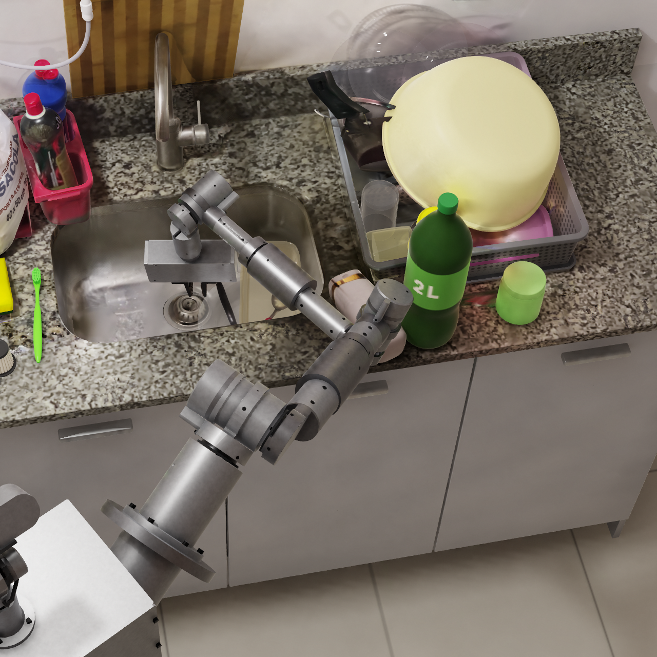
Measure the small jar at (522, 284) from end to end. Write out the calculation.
Real size ≈ 10.6 cm
Edges: (514, 324), (528, 261)
Apparent size = sqrt((528 - 514)^2 + (324 - 261)^2) = 65 px
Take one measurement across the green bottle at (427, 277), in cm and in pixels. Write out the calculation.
Real size ≈ 9.5 cm
Edges: (404, 274), (465, 283)
Apparent size = sqrt((465 - 404)^2 + (283 - 274)^2) = 62 px
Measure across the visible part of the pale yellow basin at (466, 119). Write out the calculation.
Real size ≈ 29.7 cm
Edges: (389, 102), (553, 173)
Apparent size = sqrt((553 - 389)^2 + (173 - 102)^2) = 179 px
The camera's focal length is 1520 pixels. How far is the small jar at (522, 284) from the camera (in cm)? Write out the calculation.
Depth = focal length * real size / apparent size = 1520 * 10.6 / 65 = 247.9 cm
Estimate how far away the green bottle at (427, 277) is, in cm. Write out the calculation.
Depth = focal length * real size / apparent size = 1520 * 9.5 / 62 = 232.9 cm
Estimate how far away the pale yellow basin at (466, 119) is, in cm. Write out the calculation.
Depth = focal length * real size / apparent size = 1520 * 29.7 / 179 = 252.2 cm
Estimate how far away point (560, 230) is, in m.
2.590
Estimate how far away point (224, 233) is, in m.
2.342
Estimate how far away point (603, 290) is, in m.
2.553
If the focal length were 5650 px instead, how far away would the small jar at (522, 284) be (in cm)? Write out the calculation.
Depth = focal length * real size / apparent size = 5650 * 10.6 / 65 = 921.4 cm
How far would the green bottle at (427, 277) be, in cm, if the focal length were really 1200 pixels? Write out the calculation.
Depth = focal length * real size / apparent size = 1200 * 9.5 / 62 = 183.9 cm
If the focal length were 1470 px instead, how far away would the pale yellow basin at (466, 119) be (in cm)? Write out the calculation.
Depth = focal length * real size / apparent size = 1470 * 29.7 / 179 = 243.9 cm
